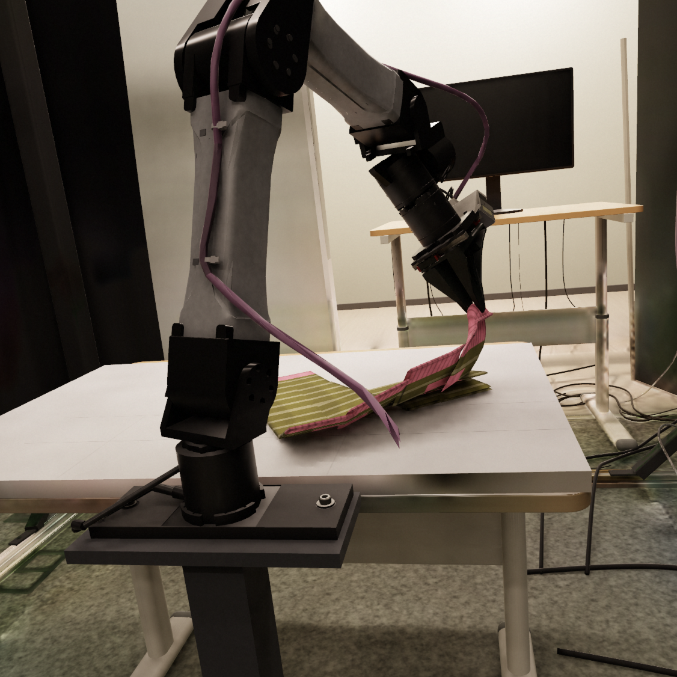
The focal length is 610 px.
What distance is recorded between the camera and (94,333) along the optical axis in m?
2.097

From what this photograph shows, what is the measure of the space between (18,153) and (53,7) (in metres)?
0.438

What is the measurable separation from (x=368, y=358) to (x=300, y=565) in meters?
0.598

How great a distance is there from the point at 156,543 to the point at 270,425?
270mm

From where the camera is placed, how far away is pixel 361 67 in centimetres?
61.7

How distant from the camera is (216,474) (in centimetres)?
47.5

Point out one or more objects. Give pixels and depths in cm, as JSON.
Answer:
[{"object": "striped cloth", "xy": [447, 380], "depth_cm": 73.5}]

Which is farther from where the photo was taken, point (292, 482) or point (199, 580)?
point (292, 482)

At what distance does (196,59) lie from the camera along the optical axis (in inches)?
19.64

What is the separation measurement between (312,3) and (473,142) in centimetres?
173.2

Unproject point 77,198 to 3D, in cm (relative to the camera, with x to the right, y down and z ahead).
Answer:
(-82.9, -44.4, 197.3)

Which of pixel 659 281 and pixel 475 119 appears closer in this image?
pixel 475 119

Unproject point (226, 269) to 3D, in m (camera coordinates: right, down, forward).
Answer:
(-0.087, -0.054, 0.480)

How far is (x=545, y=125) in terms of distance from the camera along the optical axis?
207.3cm

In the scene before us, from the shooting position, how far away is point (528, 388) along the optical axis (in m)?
0.789

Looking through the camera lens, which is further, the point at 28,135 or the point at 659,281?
the point at 659,281

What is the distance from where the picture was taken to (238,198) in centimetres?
48.5

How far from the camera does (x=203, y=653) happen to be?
1.685 ft
